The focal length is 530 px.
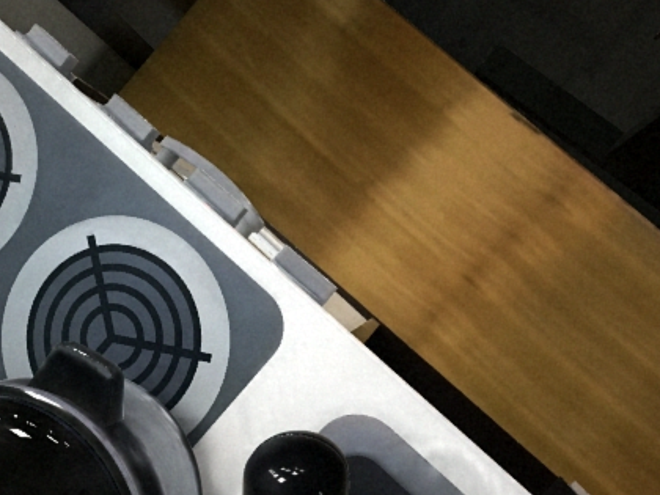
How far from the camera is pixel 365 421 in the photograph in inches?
8.89

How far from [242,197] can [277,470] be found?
0.872 feet

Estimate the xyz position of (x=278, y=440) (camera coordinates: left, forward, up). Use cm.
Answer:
(1.4, 13.7, -5.2)

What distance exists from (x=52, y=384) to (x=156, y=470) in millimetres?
51

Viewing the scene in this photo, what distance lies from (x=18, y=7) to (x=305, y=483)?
2.702 ft

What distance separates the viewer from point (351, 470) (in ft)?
0.968

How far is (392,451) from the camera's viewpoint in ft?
0.732

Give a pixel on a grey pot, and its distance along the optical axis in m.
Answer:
[140,447], 0.196 m

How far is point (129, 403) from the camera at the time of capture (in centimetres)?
21.8

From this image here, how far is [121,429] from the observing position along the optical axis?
0.195 metres

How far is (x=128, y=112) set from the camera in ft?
1.044

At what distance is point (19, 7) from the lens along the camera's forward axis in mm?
728

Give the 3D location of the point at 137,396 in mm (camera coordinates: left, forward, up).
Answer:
(85, 227, -66)

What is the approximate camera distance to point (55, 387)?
191 millimetres
